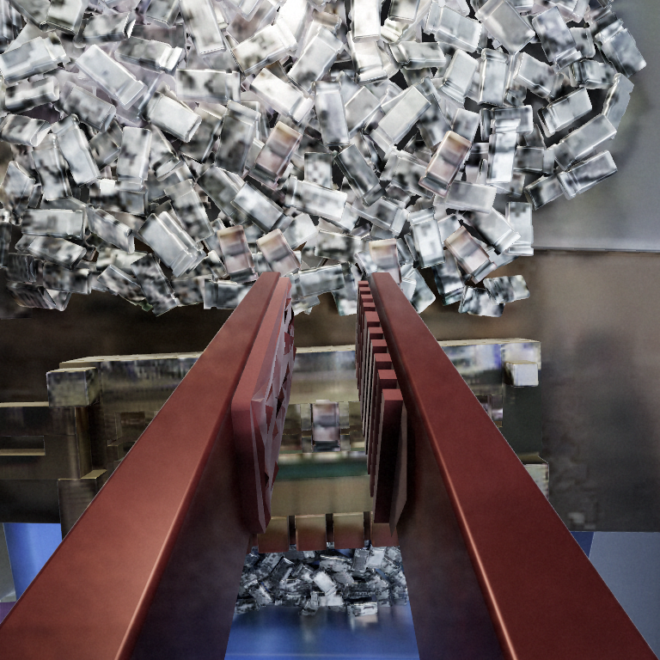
- point <363, 609> camera range: 0.20 metres
- the silvery rectangular block at <560, 47> depth (from camera): 0.11 metres
- farther from lens, point <85, 492> or point <184, 477>: point <85, 492>
- measured distance point <85, 492> to the silvery rectangular block at <560, 47>: 0.19 metres
- camera depth of point <533, 64>: 0.11 metres
- distance from point <184, 477> to point <363, 609>: 0.23 metres
- point <384, 37> z distance from camera: 0.11 metres
